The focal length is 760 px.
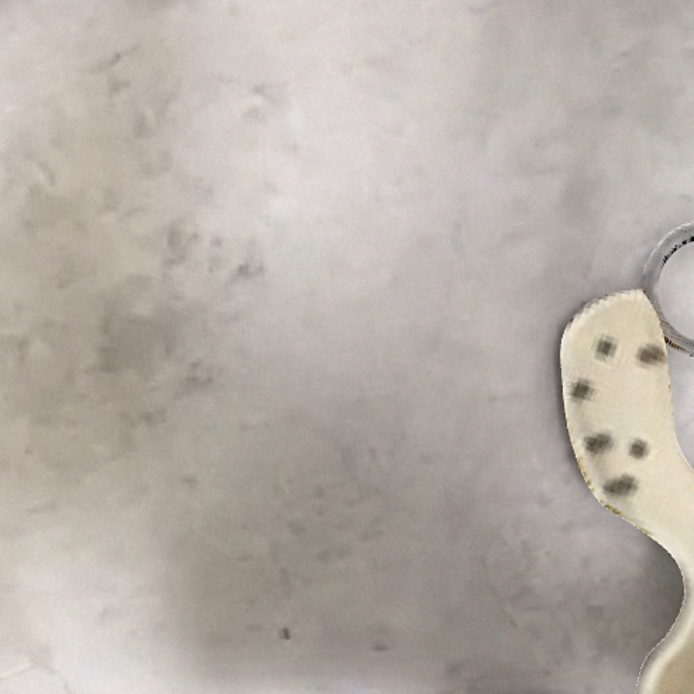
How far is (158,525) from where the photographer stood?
186mm

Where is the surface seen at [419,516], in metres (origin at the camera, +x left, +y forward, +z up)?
(-0.018, 0.180, -0.042)

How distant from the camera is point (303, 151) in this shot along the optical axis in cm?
17.1

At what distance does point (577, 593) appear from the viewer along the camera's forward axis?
0.593ft

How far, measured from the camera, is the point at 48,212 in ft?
0.580

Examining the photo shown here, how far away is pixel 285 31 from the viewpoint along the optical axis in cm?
16.8

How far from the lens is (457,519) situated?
18.0 centimetres

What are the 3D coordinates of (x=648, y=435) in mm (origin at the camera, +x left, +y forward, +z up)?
(-63, 153, -19)

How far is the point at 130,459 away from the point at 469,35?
0.397ft

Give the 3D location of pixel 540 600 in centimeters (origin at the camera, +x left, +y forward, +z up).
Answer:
(-4.9, 18.1, -6.3)

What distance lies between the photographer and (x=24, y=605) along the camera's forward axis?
0.627ft

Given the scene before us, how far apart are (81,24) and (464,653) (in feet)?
0.548

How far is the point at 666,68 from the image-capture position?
0.163 m

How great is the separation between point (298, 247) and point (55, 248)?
5.4 cm

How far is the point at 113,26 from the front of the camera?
0.171 m

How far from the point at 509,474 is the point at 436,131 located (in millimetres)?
79
